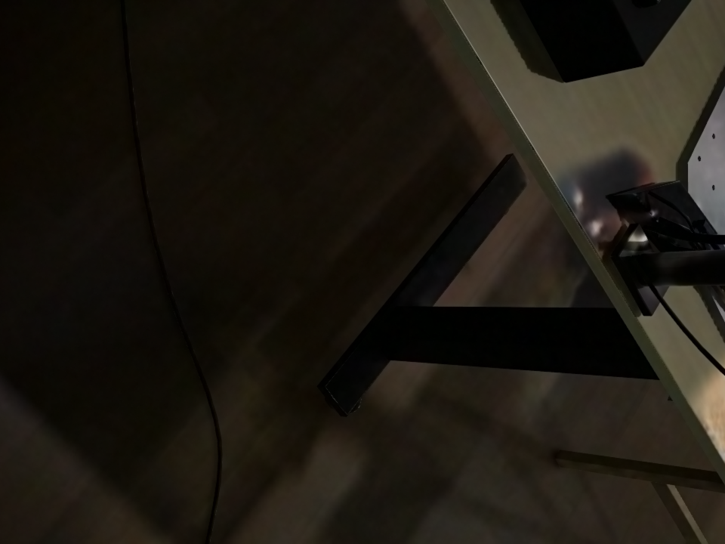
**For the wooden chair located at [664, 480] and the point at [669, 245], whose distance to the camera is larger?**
The wooden chair located at [664, 480]

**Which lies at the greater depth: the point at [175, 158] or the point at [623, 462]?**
The point at [623, 462]

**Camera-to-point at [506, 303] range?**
Approx. 6.9 feet

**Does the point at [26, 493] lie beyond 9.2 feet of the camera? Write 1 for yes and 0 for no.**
0

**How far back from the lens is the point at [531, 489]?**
Approx. 7.1 feet

